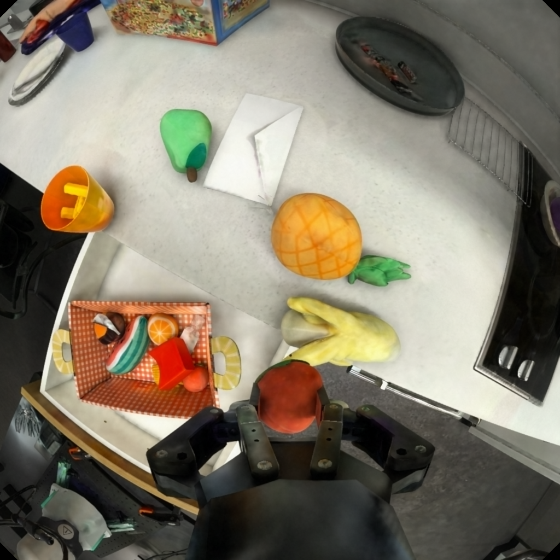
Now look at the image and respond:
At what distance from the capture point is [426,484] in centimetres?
117.7

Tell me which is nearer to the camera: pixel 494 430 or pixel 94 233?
pixel 94 233

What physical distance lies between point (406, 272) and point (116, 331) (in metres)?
0.460

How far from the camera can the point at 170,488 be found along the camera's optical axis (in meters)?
0.090

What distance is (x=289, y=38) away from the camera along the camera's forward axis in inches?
13.07

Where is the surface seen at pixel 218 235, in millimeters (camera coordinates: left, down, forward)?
(73, -53, 307)

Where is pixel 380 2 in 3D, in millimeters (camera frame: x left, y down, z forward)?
(-201, -552, 287)

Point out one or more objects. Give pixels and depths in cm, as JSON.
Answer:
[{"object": "dark gray pan", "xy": [432, 77], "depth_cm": 34.0}, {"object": "red toy fruit", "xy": [287, 385], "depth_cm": 17.0}, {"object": "orange cup", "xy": [95, 221], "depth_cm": 25.7}, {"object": "yellow banana toy", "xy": [326, 324], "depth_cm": 26.4}, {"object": "white paper envelope", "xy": [238, 154], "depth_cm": 31.1}, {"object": "orange pineapple toy", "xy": [309, 243], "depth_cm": 23.2}]

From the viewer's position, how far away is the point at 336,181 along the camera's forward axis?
0.320 m

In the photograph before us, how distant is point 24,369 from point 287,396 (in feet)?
6.349

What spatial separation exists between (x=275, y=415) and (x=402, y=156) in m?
0.366

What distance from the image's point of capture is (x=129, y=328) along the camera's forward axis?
0.411m

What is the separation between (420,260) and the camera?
322 mm

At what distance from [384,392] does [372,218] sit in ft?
3.817

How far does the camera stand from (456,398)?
316mm

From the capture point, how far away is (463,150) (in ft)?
1.086

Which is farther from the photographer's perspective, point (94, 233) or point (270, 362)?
point (270, 362)

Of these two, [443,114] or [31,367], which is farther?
[31,367]
